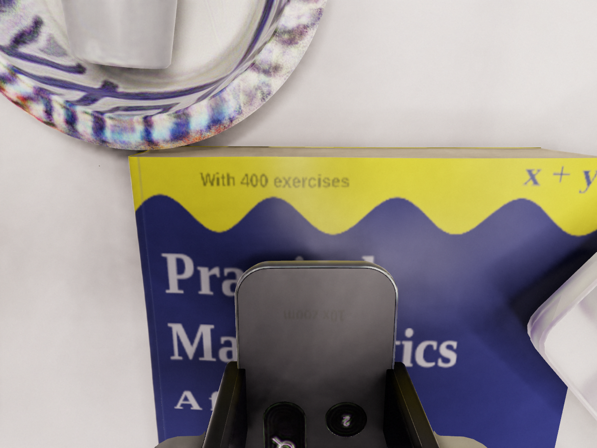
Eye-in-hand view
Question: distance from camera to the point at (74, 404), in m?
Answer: About 0.229 metres.

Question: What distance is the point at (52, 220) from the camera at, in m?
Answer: About 0.201 metres.

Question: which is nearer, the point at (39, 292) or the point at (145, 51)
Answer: The point at (145, 51).

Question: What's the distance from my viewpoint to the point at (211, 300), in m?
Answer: About 0.164 metres.

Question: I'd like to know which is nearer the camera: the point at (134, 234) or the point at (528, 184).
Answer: The point at (528, 184).

